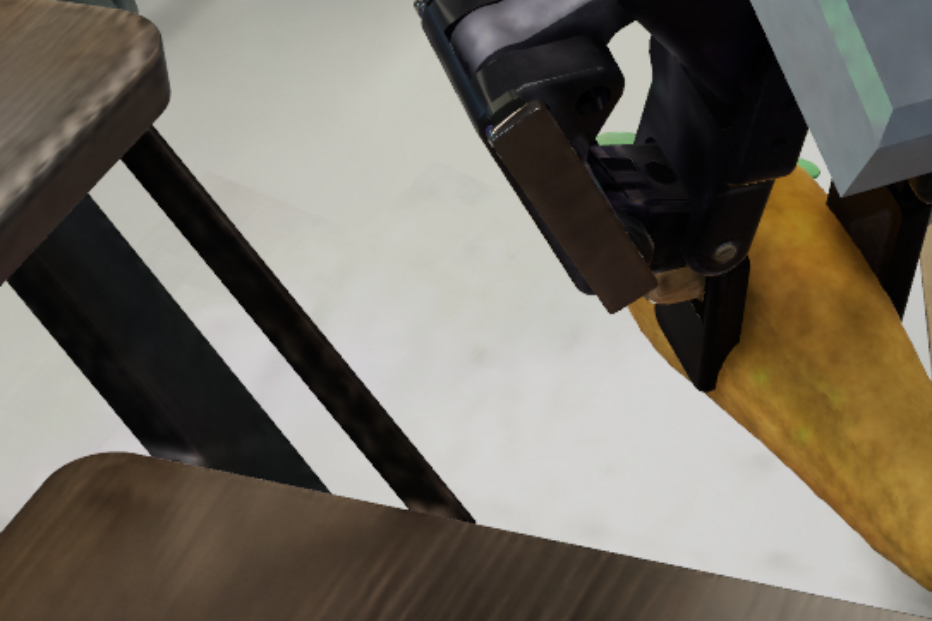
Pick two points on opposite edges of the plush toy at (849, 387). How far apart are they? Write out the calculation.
Physical size ≈ 3.2 cm
Endpoints: (757, 438), (916, 351)
Size in the image = sqrt((916 - 757)^2 + (438 - 351)^2) = 181 px
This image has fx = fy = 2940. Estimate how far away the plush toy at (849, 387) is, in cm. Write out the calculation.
Depth = focal length * physical size / size in the image = 2940 * 3.2 / 181 = 52.0 cm
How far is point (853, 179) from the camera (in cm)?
34.6
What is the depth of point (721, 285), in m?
0.507
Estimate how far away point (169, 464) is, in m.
0.740
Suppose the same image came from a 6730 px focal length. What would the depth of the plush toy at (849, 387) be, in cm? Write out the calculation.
Depth = focal length * physical size / size in the image = 6730 * 3.2 / 181 = 119.0 cm
